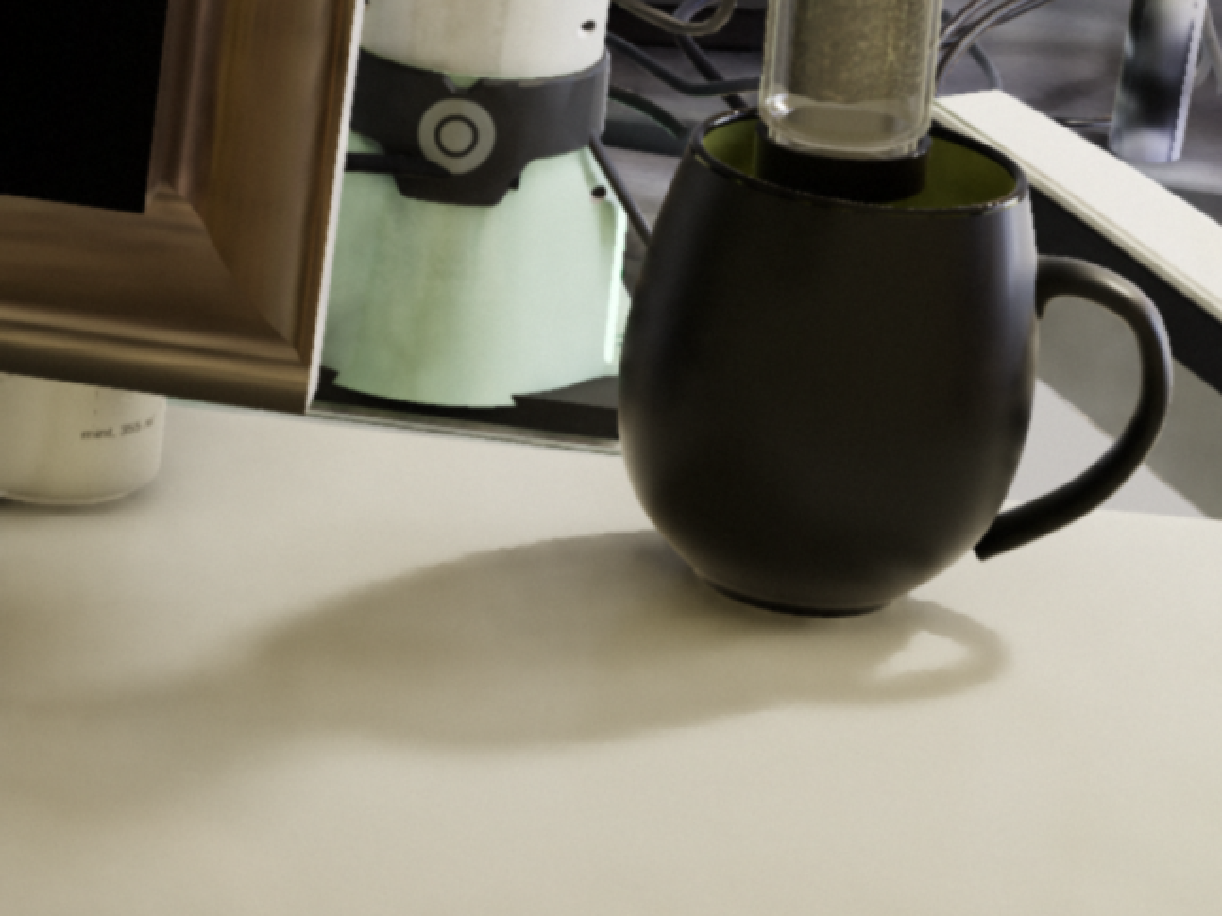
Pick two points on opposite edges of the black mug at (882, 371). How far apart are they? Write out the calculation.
Real span ≈ 14.0 cm
Opposite edges: (621, 344), (1169, 402)
Span in the image = √((1169 - 621)² + (402 - 344)²) = 551 px
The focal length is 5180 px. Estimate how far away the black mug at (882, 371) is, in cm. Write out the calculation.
Distance from the camera = focal length · real span / span in the image = 5180 · 14.0 / 551 = 131.6 cm
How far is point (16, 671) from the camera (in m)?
1.200
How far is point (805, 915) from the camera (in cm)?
113.4
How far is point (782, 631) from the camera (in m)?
1.298
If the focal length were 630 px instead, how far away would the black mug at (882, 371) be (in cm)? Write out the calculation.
Distance from the camera = focal length · real span / span in the image = 630 · 14.0 / 551 = 16.0 cm
